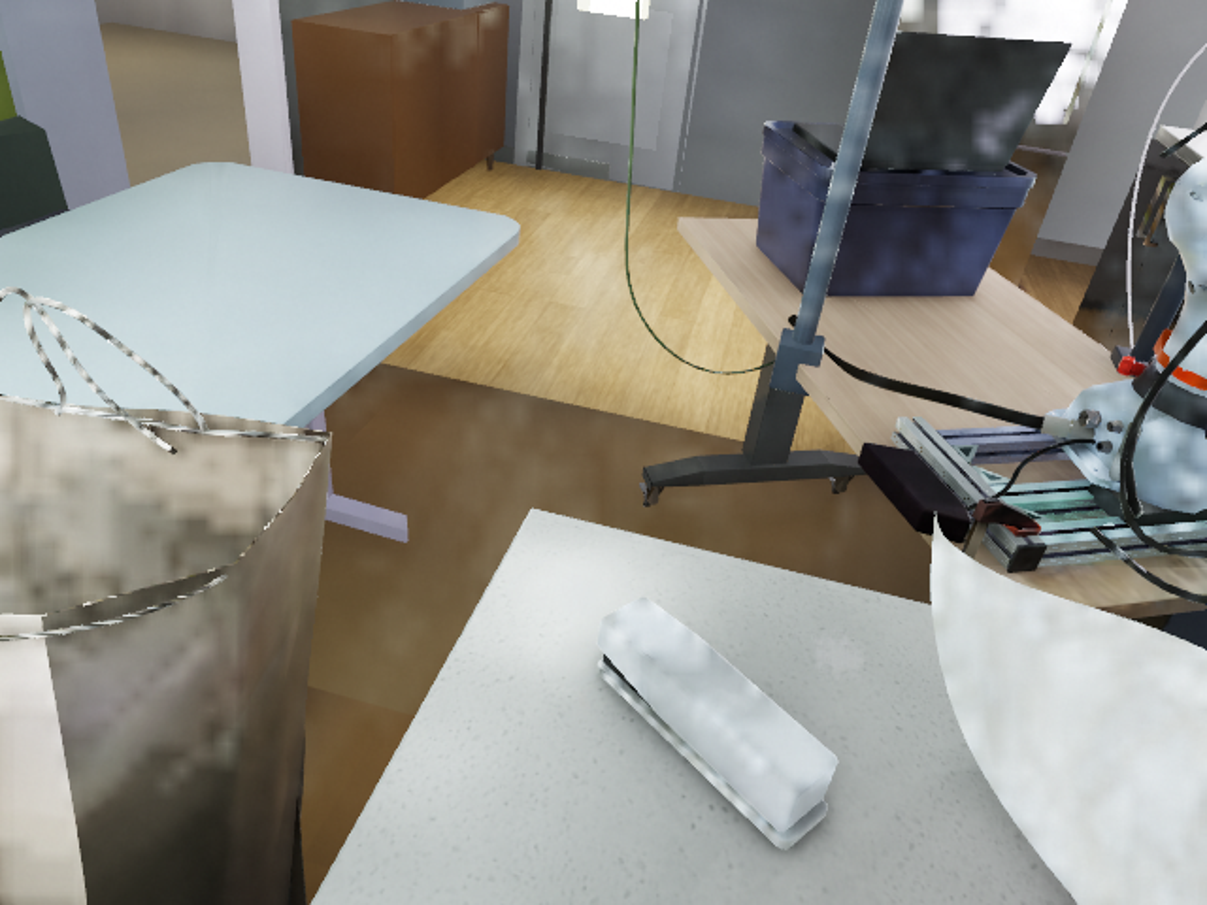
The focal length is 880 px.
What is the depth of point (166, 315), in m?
1.32
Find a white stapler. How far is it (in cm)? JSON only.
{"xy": [636, 645], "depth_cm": 54.1}
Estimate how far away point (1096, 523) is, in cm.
103.3
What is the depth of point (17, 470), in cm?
63.9
